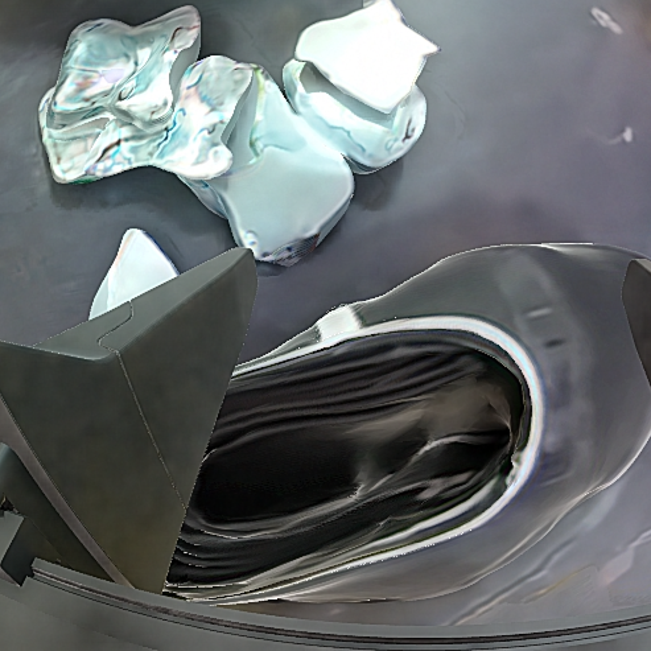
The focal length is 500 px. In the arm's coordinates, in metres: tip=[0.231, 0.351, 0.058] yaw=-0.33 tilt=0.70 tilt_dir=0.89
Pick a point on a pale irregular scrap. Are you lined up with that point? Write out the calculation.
Pale irregular scrap: at (363, 62)
Spot straight below the gripper: (347, 304)
Offset right in the picture ≈ -0.003 m
Offset up in the picture ≈ 0.112 m
Picture right, in the arm's axes = (cos(yaw), sin(yaw)) = (cos(-0.33), sin(-0.33)) = (0.946, -0.324)
Picture up, in the arm's axes = (-sin(yaw), cos(yaw)) = (0.324, 0.946)
Move = offset right · picture right + offset up · picture up = -0.003 · (0.946, -0.324) + 0.112 · (0.324, 0.946) = (0.033, 0.107) m
Target = tip + move = (0.231, 0.351) + (0.033, 0.107) = (0.264, 0.458) m
Length of the move = √(0.033² + 0.107²) = 0.112 m
Lined up (within 0.02 m)? 0.112 ≥ 0.02, so no
